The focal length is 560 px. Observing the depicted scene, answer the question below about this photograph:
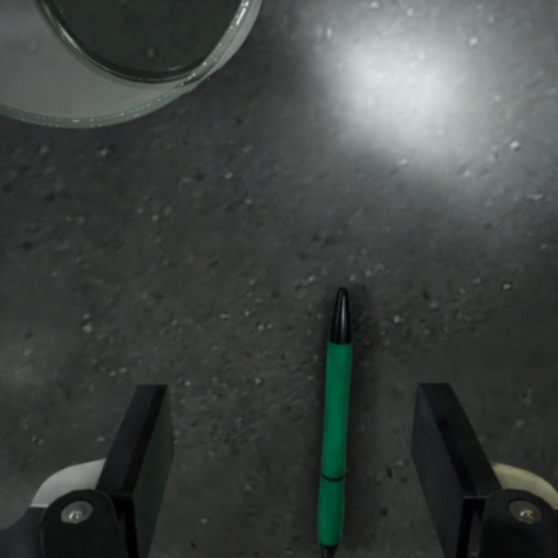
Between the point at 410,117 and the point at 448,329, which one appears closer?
the point at 410,117

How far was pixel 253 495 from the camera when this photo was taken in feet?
0.877

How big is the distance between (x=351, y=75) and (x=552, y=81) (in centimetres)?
7.1

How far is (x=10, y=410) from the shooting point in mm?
248

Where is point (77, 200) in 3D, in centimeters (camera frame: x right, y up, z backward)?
(-7.6, 2.9, -21.2)

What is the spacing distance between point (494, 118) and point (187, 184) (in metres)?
0.115

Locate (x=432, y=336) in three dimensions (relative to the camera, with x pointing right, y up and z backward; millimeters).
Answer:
(64, -24, -235)

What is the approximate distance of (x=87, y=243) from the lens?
0.717 ft

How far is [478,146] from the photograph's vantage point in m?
0.206

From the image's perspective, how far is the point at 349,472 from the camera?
26.3 centimetres

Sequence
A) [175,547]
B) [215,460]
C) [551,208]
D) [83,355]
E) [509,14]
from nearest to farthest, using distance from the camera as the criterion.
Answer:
[509,14]
[551,208]
[83,355]
[215,460]
[175,547]

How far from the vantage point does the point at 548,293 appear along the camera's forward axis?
8.99 inches

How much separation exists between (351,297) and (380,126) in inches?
2.68

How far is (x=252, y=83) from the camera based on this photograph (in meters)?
0.197

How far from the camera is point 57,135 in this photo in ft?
0.666

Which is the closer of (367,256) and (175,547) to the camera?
(367,256)
